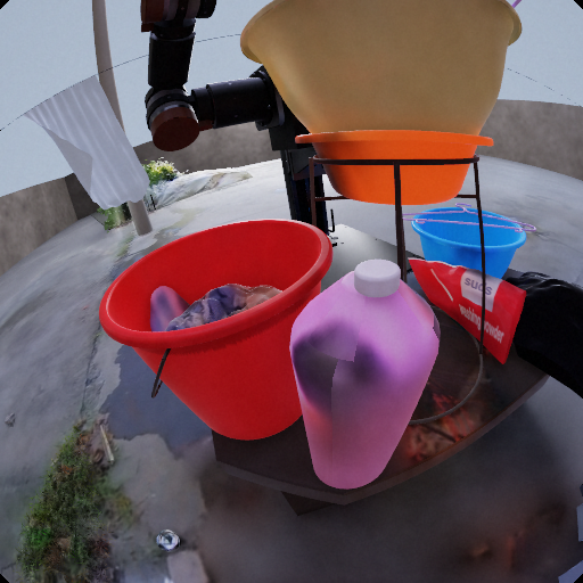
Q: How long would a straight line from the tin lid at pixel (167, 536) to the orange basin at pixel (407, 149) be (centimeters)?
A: 102.5 cm
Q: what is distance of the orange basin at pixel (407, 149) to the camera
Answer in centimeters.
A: 25.4 cm
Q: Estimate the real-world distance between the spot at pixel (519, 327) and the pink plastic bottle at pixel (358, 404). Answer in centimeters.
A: 51.1 cm
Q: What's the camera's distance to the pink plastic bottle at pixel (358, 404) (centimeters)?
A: 18.9 cm
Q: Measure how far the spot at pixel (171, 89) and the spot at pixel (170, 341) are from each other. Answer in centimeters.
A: 64.0 cm
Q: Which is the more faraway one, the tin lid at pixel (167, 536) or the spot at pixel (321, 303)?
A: The tin lid at pixel (167, 536)
